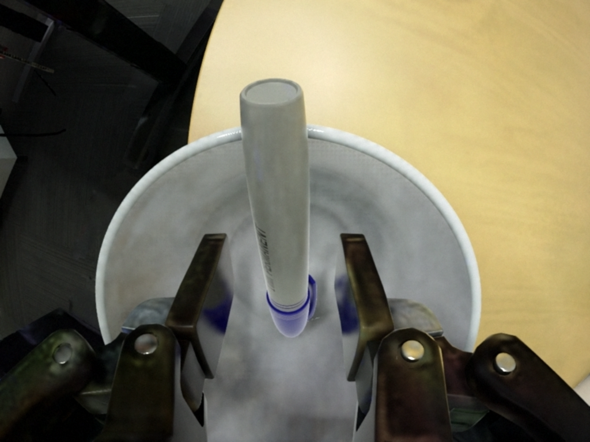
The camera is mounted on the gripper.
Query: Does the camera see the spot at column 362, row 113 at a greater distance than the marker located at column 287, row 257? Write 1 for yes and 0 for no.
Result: 1
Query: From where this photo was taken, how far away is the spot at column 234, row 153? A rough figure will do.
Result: Approximately 9 cm.
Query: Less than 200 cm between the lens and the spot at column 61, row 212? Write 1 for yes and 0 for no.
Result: 1
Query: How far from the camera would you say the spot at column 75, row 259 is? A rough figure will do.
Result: Approximately 95 cm.
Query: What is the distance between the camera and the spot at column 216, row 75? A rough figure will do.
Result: Approximately 15 cm.
